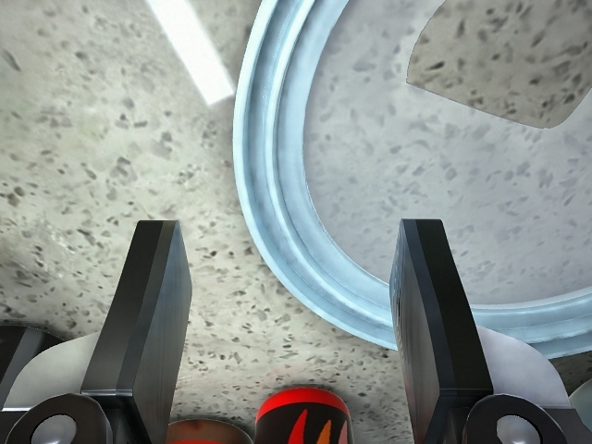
### Which is closest to the camera between point 414,429 and point 60,45? Answer in a sentence.
Point 414,429 is nearer the lens.

### Which is closest to the camera between point 564,375 and point 388,442? Answer in a sentence.
The nearer one is point 564,375.

### Which sits further from the lens, point 338,273 or point 199,130? Tell me briefly.
point 338,273

### Estimate depth: point 536,103. No need to be exact. Tell me briefly.
Depth: 15 centimeters.

